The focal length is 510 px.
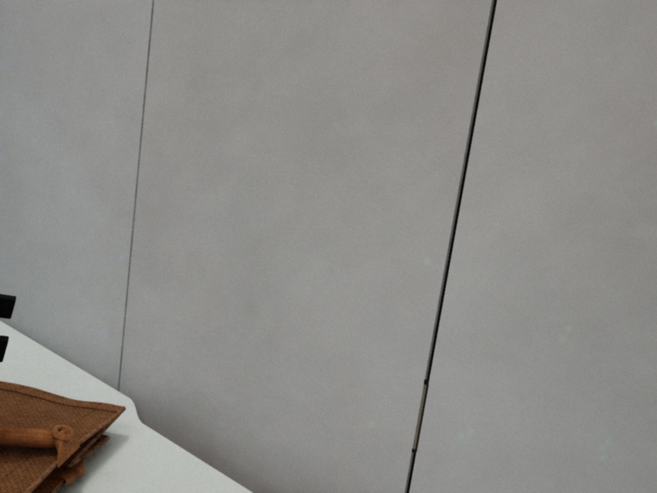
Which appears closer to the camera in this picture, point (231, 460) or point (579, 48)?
point (579, 48)

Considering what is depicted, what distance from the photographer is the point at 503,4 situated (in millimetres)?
363

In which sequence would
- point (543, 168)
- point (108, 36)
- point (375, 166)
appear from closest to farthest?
point (543, 168), point (375, 166), point (108, 36)

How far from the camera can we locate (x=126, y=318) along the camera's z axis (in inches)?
24.84

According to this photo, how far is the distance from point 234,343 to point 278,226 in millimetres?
135

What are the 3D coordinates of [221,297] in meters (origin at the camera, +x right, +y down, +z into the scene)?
(-0.113, 0.054, 0.535)

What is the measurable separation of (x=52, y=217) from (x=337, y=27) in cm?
51.3

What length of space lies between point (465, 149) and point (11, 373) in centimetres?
61.7

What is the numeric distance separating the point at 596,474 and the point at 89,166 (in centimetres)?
64.5

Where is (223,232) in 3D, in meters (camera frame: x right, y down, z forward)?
(-0.109, -0.014, 0.530)

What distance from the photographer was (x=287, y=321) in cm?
48.5

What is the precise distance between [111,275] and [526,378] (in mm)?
507

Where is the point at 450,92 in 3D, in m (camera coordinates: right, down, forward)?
(0.093, -0.117, 0.387)

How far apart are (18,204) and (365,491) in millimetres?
671

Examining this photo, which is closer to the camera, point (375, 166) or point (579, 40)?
point (579, 40)

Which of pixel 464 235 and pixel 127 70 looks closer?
pixel 464 235

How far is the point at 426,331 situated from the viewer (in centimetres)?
40.5

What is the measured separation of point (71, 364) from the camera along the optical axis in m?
0.697

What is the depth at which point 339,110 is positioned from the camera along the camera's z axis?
0.444m

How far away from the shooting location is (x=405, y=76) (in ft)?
1.337

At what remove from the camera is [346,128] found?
44.1 cm

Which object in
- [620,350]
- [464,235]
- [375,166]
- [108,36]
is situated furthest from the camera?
[108,36]

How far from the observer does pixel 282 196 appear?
0.484 m
